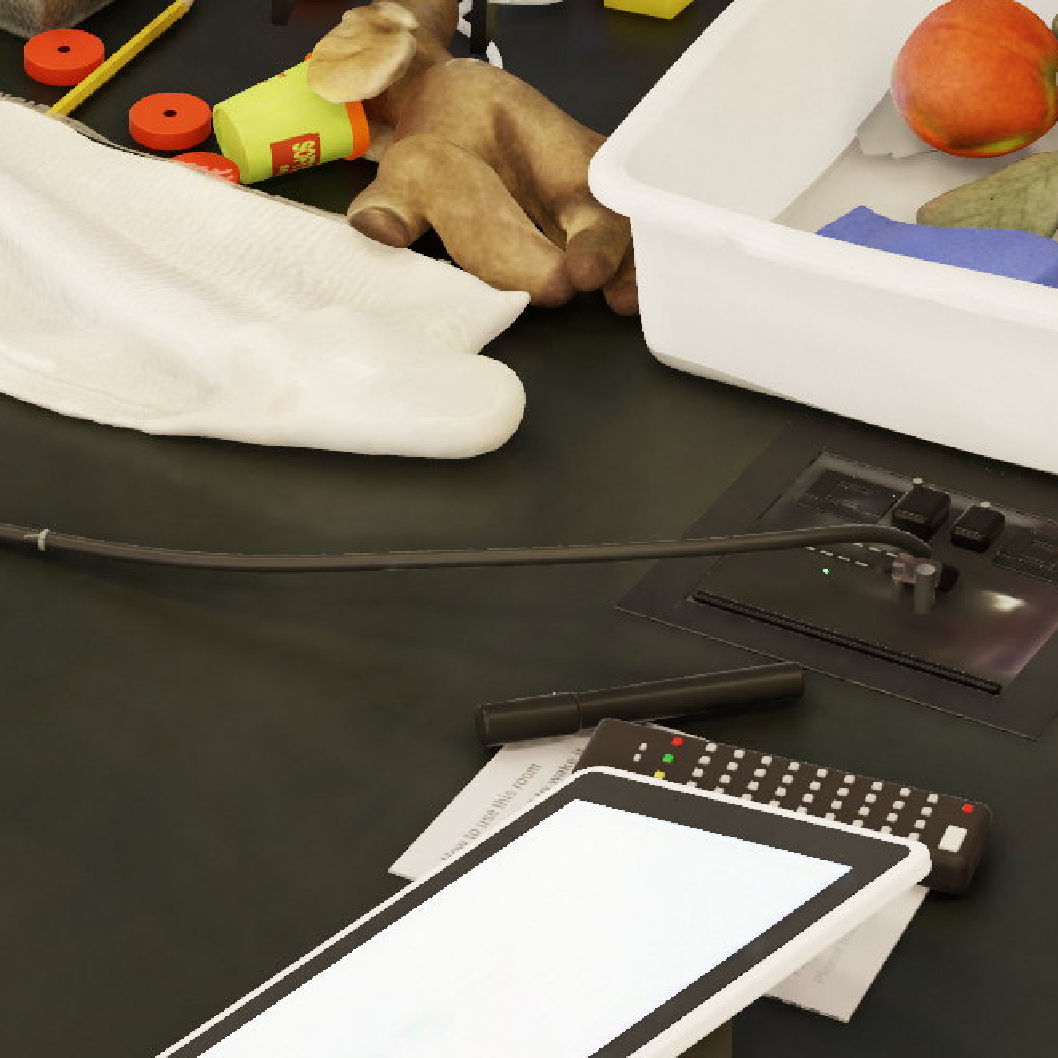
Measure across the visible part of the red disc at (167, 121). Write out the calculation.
Actual span: about 3.5 cm
Edge pixels: (129, 121), (210, 121)
Span in the image = 210 - 129 = 81 px
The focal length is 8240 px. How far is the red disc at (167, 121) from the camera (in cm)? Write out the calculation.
Depth = focal length * actual span / span in the image = 8240 * 3.5 / 81 = 356.0 cm
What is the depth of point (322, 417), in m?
3.40
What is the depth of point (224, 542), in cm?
335.8
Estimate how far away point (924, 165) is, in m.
3.61
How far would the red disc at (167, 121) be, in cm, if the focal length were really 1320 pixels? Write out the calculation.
Depth = focal length * actual span / span in the image = 1320 * 3.5 / 81 = 57.0 cm
